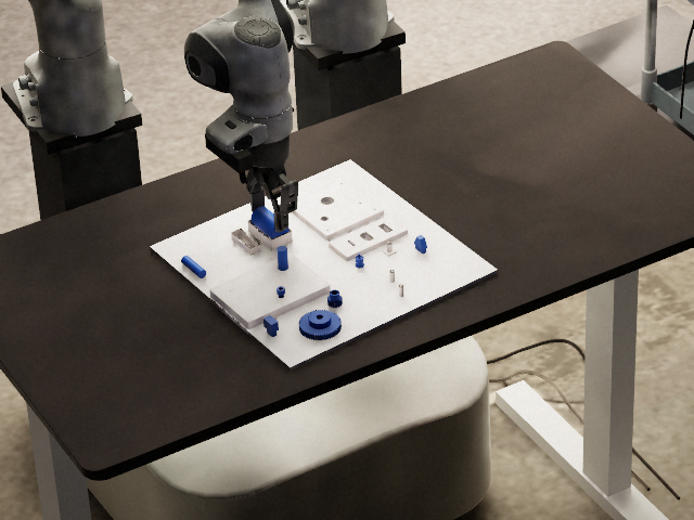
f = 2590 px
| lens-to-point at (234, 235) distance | 400 cm |
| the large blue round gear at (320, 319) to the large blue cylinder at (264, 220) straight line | 24 cm |
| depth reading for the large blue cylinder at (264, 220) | 399 cm |
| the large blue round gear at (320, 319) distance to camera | 382 cm |
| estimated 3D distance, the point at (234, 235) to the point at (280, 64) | 33 cm |
